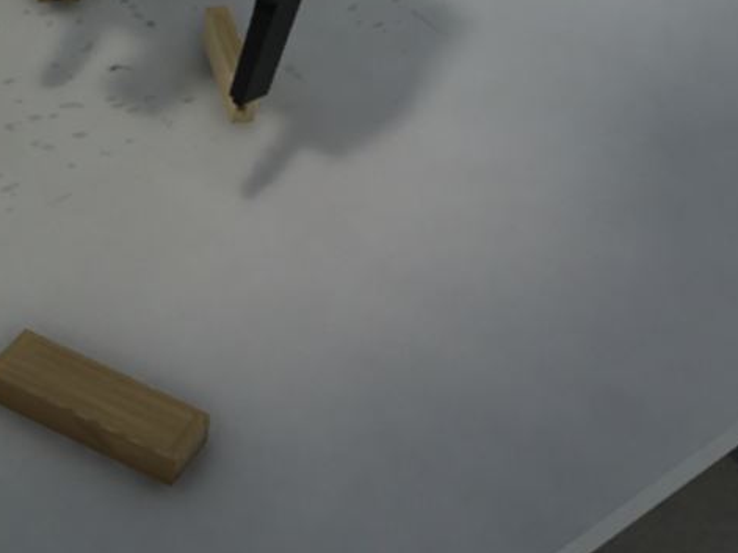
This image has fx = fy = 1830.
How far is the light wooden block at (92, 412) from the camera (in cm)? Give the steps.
Physical span: about 2.5 cm
Endpoints: (78, 443), (113, 369)
Apparent span = sqrt((113 - 78)^2 + (443 - 369)^2) = 82 px
Distance from the camera = focal length * physical span / apparent span = 1830 * 2.5 / 82 = 55.8 cm
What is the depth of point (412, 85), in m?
0.716
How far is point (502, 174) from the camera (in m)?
0.684
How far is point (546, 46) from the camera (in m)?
0.750
